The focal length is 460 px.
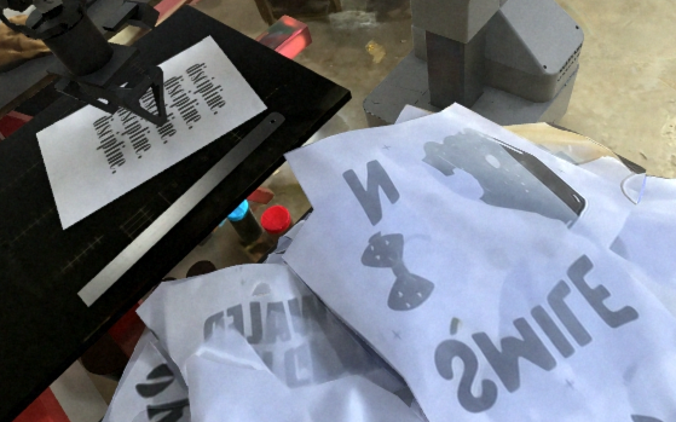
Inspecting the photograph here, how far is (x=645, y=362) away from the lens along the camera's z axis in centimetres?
34.8

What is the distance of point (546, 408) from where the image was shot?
1.107 ft

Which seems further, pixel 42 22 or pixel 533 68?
pixel 533 68

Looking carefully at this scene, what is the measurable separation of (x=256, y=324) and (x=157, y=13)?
17.09 inches

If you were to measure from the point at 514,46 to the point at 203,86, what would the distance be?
936 millimetres

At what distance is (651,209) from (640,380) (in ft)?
0.58

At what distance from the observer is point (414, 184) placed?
417 mm

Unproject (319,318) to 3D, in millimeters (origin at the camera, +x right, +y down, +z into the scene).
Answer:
(-15, 90, 393)

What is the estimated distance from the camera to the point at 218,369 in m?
0.39

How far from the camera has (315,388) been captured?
0.37m

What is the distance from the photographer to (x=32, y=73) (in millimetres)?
794

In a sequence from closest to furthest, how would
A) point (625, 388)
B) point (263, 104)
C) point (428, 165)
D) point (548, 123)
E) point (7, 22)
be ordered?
1. point (625, 388)
2. point (428, 165)
3. point (7, 22)
4. point (548, 123)
5. point (263, 104)

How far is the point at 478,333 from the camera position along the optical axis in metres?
0.37

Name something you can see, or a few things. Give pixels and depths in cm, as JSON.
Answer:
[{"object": "printed sheets", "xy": [265, 339], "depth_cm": 39.1}, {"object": "white paper sheet", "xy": [115, 145], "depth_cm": 64.6}]

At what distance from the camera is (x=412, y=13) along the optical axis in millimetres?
1152

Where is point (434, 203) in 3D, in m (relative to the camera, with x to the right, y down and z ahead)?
(0.086, -0.007, 0.410)

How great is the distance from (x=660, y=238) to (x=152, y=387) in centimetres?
48.8

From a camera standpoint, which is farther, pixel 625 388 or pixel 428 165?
pixel 428 165
